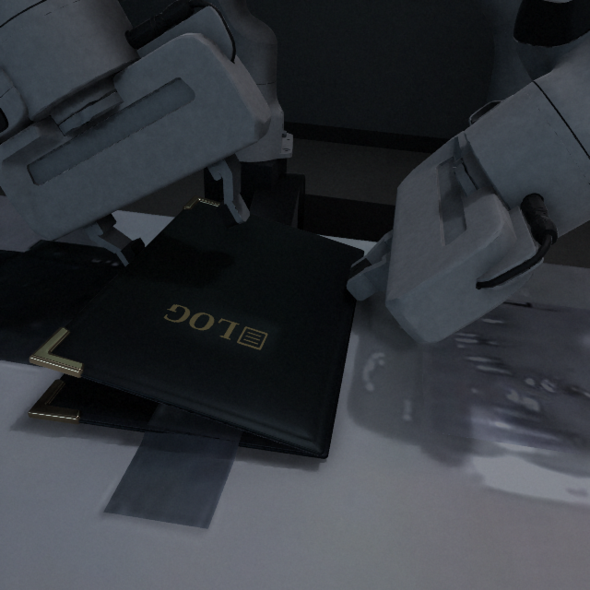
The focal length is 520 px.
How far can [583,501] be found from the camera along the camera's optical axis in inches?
10.06

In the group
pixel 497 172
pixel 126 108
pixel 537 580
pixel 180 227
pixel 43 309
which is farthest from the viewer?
pixel 180 227

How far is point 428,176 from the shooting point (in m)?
0.398

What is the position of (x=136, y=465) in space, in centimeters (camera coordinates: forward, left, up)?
(26.0, 7.9, -8.5)

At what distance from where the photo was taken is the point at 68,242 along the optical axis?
0.455m

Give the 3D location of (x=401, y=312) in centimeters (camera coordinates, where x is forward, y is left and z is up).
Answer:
(27.7, -5.6, -0.9)

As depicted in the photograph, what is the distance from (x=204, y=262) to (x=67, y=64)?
147 millimetres

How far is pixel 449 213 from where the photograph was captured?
32.0 cm

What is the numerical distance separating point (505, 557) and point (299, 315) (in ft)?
0.592

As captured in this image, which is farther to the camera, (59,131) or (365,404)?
(59,131)

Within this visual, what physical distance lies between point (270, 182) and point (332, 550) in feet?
2.852

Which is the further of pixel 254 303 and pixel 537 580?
pixel 254 303

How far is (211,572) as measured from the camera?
0.217 m

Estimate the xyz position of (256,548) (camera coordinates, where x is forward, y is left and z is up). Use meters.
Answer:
(0.226, 0.017, -0.110)

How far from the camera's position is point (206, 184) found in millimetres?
1059

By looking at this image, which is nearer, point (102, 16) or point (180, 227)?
point (102, 16)

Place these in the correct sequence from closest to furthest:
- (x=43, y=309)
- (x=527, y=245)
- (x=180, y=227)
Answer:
(x=527, y=245), (x=43, y=309), (x=180, y=227)

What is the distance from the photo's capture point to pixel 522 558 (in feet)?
0.751

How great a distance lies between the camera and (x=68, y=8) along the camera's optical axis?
29.6 cm

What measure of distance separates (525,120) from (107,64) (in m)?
0.243

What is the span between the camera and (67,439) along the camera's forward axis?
0.891 ft

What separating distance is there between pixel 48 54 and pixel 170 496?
0.252 m

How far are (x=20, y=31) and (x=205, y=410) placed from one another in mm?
235
